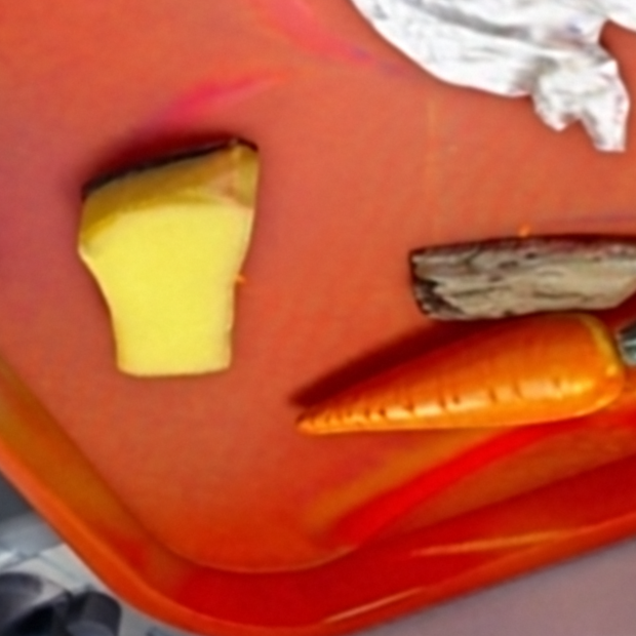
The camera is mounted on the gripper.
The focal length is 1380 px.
How long would a straight line from the carrot at (551, 371) to the yellow wedge at (200, 229) be (mm)? Around 102 mm.
What distance separates point (484, 516) from point (515, 214) (mm)? Around 115 mm.
How far does the carrot at (551, 371) lie from the point of view of this shot (mm)? Around 371 mm.
Camera distance of the yellow wedge at (200, 229) (mm)? Around 341 mm.
Based on this photo, what's the distance between point (254, 159) and point (610, 261) (mm)? Around 100 mm.
Tell me how far into the scene point (484, 516) sits, measured from the camera. (Unit: mm) Around 442 mm.
